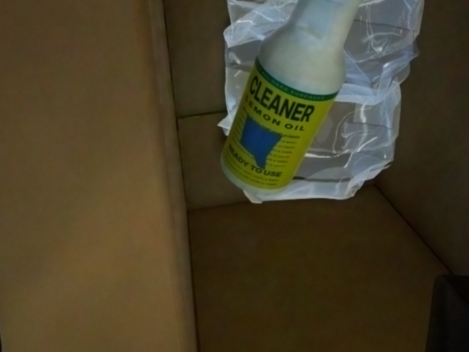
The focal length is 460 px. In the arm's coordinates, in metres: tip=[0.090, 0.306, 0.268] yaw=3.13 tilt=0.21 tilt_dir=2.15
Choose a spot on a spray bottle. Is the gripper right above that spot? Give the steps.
Spray bottle: at (314, 75)
Spot straight below the gripper: (180, 36)
Offset right in the picture: about 0.087 m
Offset up in the picture: about -0.009 m
Picture right, in the arm's axes = (cos(yaw), sin(yaw)) = (cos(3.13), sin(3.13)) = (-1.000, 0.012)
Picture up, in the arm's axes = (-sin(yaw), cos(yaw)) = (-0.012, -1.000)
Move = offset right * picture right + offset up * picture up = 0.087 * (-1.000, 0.012) + (-0.009) * (-0.012, -1.000) = (-0.087, 0.010) m
New position = tip + move = (0.090, 0.306) + (-0.087, 0.010) = (0.003, 0.316) m
Length of the move = sqrt((-0.087)^2 + 0.010^2) = 0.088 m
Lined up (within 0.02 m)? 0.088 >= 0.02, so no
